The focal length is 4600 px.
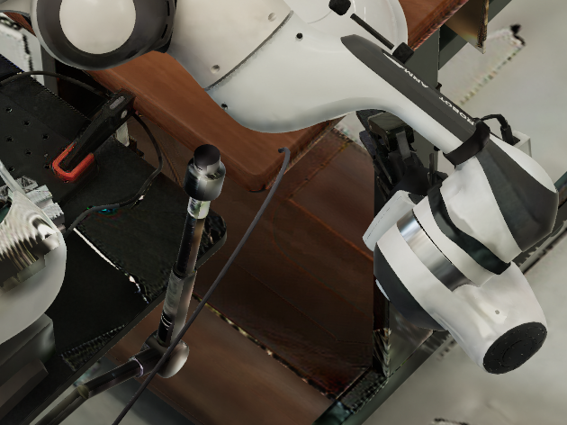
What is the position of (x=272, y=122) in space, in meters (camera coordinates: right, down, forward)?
(-0.010, -0.081, 4.191)

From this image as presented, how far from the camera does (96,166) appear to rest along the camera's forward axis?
453.9 cm

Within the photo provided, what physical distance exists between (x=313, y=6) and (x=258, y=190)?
0.189 metres

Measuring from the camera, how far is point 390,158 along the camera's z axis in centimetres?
443.0

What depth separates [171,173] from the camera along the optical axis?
17.531 ft

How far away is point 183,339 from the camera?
205.43 inches

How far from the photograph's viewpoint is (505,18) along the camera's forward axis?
5.541 meters

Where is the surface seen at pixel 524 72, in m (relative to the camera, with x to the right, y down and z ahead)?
(0.287, -0.167, 5.496)

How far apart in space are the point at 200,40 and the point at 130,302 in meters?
0.391

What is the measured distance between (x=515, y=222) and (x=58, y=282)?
45.9 centimetres

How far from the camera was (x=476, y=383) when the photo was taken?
525.6 cm

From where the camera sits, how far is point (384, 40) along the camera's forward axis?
4.315 meters

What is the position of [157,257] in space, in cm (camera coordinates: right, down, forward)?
(-12.3, 4.4, 449.4)

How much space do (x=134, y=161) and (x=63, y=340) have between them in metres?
0.218

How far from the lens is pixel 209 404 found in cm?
516.9

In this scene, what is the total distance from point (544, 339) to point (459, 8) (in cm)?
47.7

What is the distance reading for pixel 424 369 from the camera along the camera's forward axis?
526.8cm
